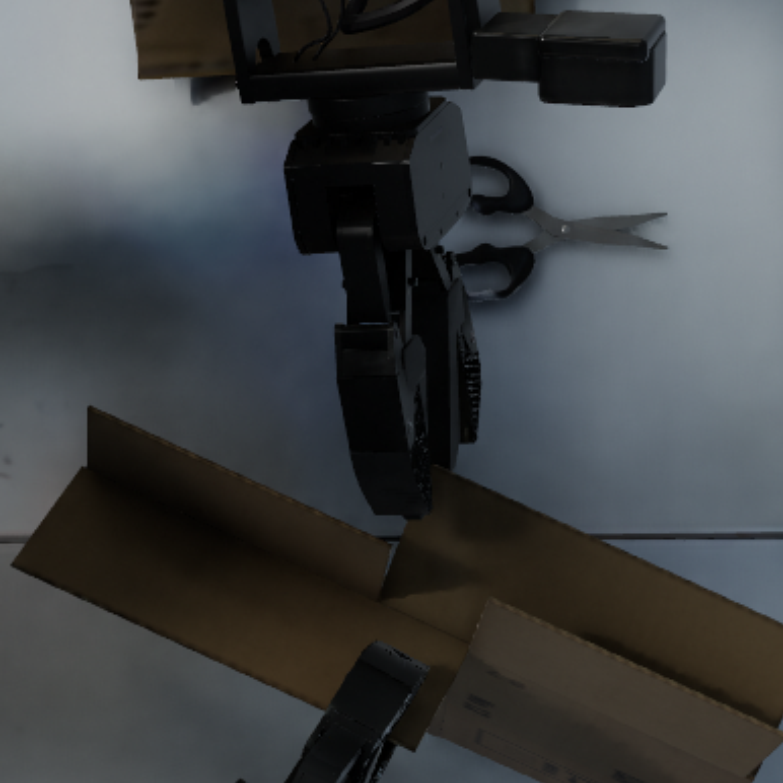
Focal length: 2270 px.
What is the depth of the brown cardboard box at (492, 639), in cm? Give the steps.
True span: about 33.1 cm
Endpoints: (87, 453), (762, 763)
Span in the image = sqrt((762 - 87)^2 + (763 - 453)^2) = 743 px
Depth = focal length * true span / span in the image = 2270 * 33.1 / 743 = 101.1 cm
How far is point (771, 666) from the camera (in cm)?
101.0
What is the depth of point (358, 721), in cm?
91.8
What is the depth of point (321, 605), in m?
1.02
